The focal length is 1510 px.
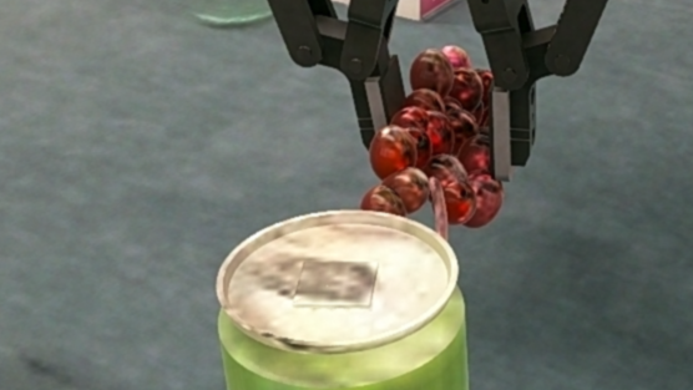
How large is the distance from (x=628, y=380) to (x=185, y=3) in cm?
42.0

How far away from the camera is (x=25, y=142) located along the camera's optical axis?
0.730 metres

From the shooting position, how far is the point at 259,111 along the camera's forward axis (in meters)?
0.740

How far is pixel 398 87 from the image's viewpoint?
543 millimetres

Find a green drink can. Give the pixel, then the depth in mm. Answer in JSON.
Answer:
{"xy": [393, 366], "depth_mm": 336}

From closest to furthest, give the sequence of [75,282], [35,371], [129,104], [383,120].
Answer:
[383,120] < [35,371] < [75,282] < [129,104]

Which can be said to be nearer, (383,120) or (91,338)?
(383,120)

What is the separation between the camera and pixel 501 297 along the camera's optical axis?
1.927ft

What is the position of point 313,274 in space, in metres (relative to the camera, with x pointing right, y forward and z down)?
(-0.008, 0.352, 0.019)

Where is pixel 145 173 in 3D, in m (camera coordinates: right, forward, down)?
(-0.093, 0.694, -0.010)

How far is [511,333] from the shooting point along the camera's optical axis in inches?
22.31

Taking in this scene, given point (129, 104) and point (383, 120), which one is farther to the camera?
point (129, 104)

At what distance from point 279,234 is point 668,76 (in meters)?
0.412

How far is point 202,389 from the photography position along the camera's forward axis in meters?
0.552

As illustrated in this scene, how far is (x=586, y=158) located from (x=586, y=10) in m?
0.192

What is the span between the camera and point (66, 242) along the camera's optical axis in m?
0.647

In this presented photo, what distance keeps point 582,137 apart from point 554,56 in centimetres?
19.5

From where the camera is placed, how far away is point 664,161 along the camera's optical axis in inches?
26.28
